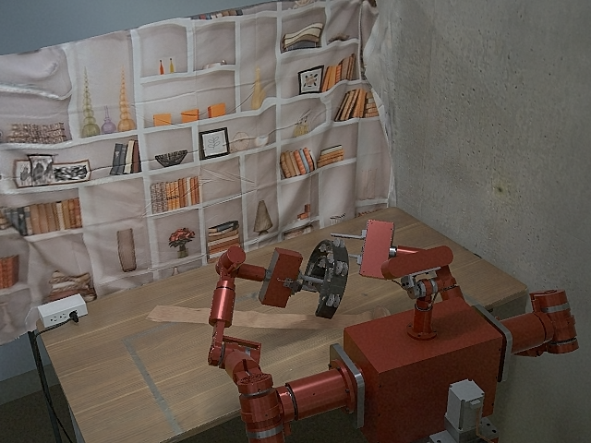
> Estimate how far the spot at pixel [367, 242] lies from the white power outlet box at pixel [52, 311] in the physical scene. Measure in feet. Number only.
3.4
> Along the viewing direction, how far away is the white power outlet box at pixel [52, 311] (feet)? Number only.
7.3
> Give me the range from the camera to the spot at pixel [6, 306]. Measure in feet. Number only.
7.2
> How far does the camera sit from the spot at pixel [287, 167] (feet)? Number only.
8.6
